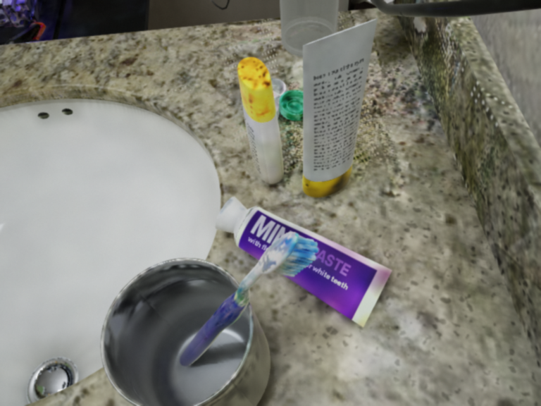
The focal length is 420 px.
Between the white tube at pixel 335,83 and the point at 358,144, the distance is 5.6 in.
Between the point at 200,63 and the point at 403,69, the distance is 9.2 in.
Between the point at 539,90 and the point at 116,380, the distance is 13.1 in.
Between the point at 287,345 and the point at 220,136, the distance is 8.7 in.
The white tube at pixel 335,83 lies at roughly 11.1 in from the camera.
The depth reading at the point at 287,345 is 12.4 in.
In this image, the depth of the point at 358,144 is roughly 16.3 in.
